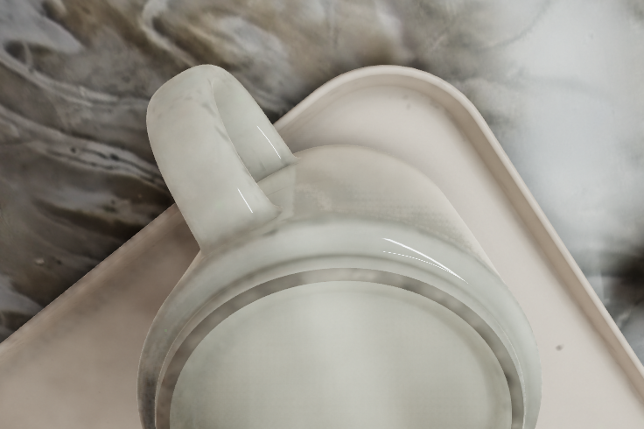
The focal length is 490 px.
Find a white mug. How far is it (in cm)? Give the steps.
Position in the image: (410, 375)
Endpoints: (159, 309), (529, 322)
Apparent span = sqrt((529 - 159)^2 + (322 - 309)^2) = 370 px
Real span ≈ 6.9 cm
Distance from the camera = focal length * real span / apparent span = 490 * 6.9 / 370 = 9.1 cm
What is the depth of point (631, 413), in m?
0.201
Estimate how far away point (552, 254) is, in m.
0.166
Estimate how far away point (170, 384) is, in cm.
8.8
